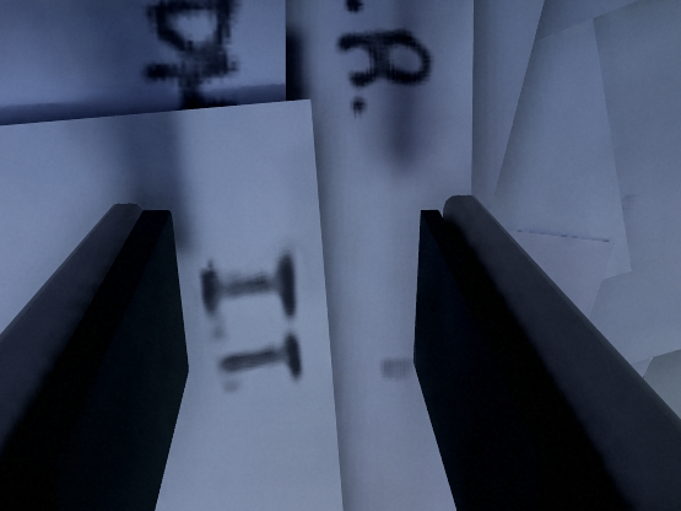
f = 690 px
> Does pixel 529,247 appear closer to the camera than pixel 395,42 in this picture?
Nope.
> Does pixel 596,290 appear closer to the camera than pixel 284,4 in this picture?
Nope.
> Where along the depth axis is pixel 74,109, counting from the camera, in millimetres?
90
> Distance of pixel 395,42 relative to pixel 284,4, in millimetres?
20
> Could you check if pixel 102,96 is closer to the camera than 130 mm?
Yep.
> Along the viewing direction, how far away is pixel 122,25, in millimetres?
87
